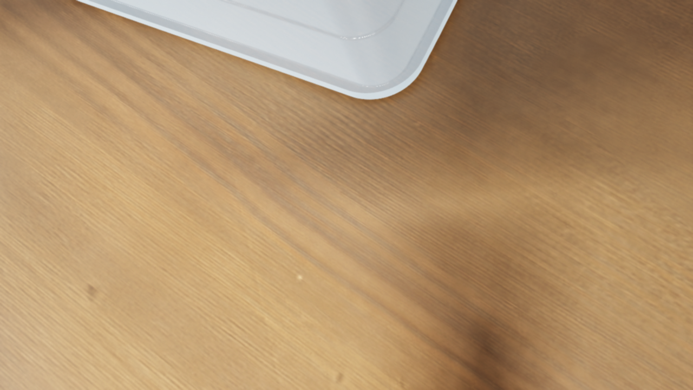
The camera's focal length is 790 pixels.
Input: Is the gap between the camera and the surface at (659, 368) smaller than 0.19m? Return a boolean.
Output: False
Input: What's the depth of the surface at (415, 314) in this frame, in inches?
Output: Depth: 10.9in.
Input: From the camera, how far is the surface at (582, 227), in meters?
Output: 0.279m from the camera.
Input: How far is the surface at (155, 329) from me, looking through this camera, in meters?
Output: Looks like 0.291m.
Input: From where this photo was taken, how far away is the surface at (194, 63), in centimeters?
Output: It's about 32.9cm away.
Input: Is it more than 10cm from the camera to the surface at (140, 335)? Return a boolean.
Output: True
